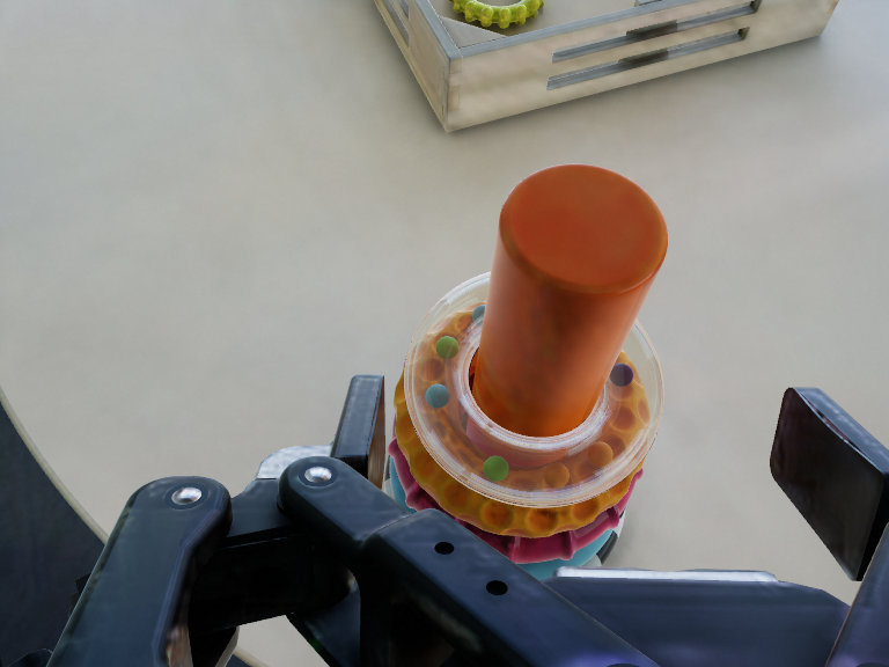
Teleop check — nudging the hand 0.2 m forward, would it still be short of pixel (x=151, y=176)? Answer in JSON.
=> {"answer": true}
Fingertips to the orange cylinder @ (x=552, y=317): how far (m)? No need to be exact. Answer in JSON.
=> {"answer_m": 0.02}
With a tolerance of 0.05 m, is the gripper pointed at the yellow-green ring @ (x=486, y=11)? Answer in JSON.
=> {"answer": false}
